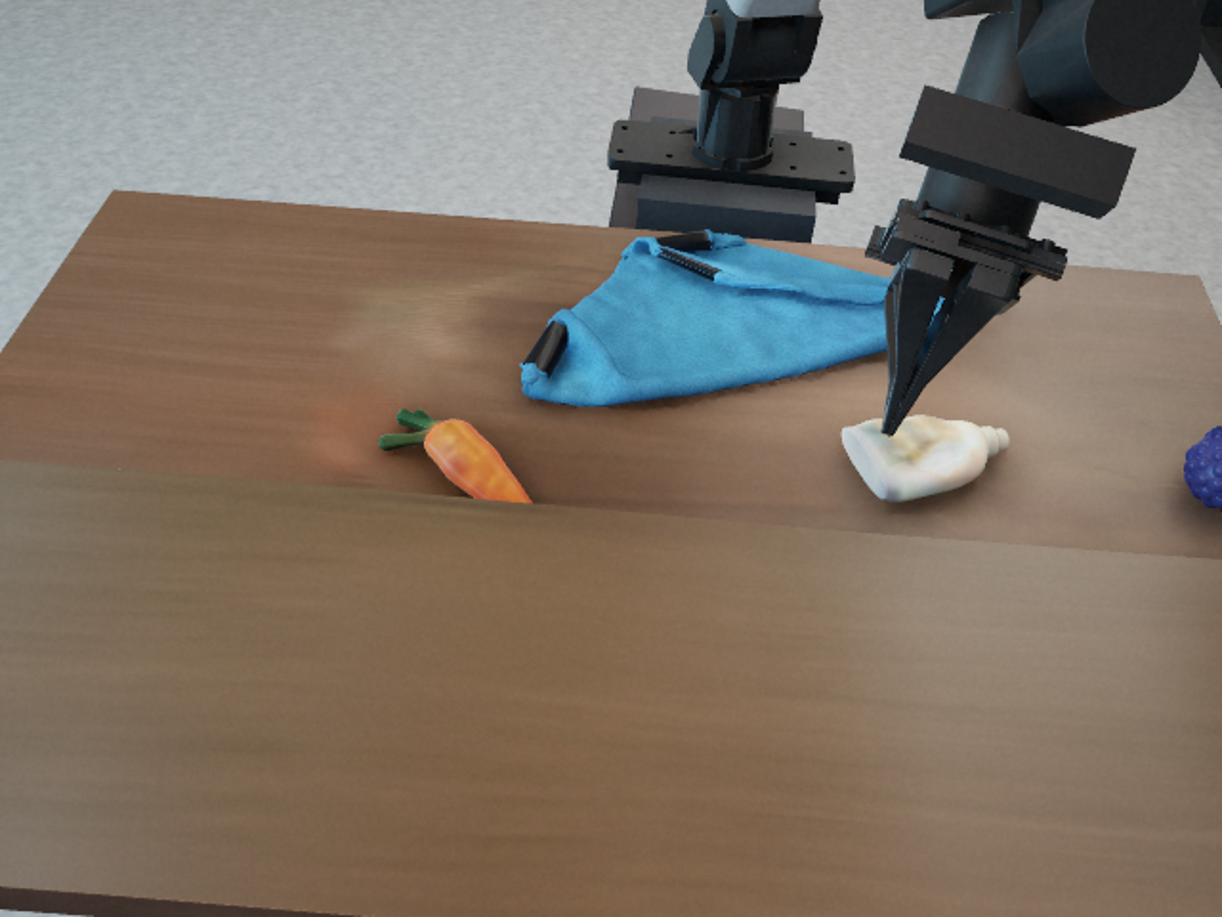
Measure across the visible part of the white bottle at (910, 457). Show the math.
Actual size ≈ 9.6 cm
Endpoints: (853, 463), (1006, 449)
Size in pixels = √((1006 - 853)² + (463 - 449)²) = 154 px
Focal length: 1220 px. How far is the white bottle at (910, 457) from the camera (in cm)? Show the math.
Depth = focal length · actual size / size in pixels = 1220 · 9.6 / 154 = 76.1 cm
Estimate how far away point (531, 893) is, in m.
0.393
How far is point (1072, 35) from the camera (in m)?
0.514
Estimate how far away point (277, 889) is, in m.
0.388
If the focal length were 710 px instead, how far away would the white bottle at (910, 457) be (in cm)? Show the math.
Depth = focal length · actual size / size in pixels = 710 · 9.6 / 154 = 44.3 cm
